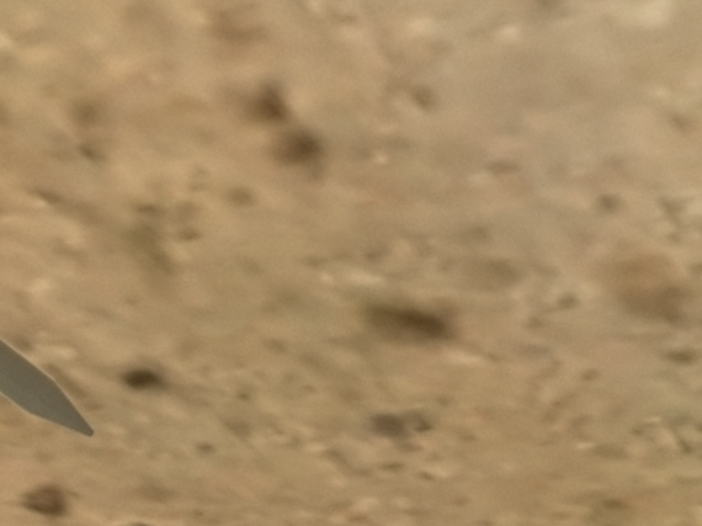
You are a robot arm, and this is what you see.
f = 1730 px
The z-distance from the camera to the surface at 51,394 is 6.4 inches.
The camera sees the surface at 20,386 at a depth of 6.3 inches.
In this image, the depth of the surface at 57,412 is roughly 6.4 inches.
From where the picture was taken, the surface at 51,393 is about 6.4 inches away.
